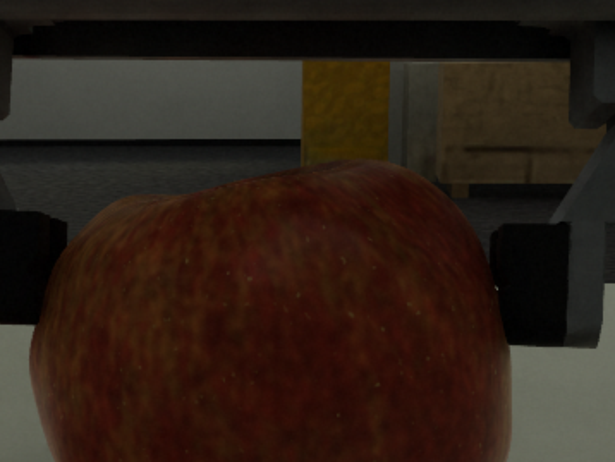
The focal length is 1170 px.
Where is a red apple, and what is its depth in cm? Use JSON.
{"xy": [356, 416], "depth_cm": 15.2}
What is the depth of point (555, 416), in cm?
46.4
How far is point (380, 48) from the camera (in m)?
0.192
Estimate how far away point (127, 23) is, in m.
0.199
